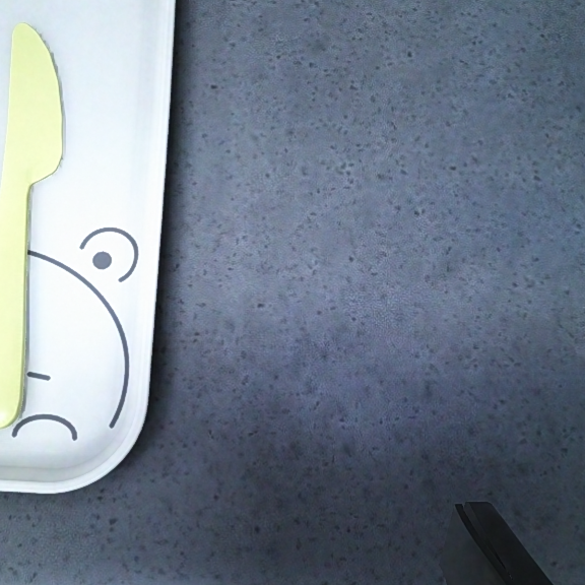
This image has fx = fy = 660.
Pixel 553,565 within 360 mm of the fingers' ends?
Yes
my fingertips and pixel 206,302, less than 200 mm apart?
Yes
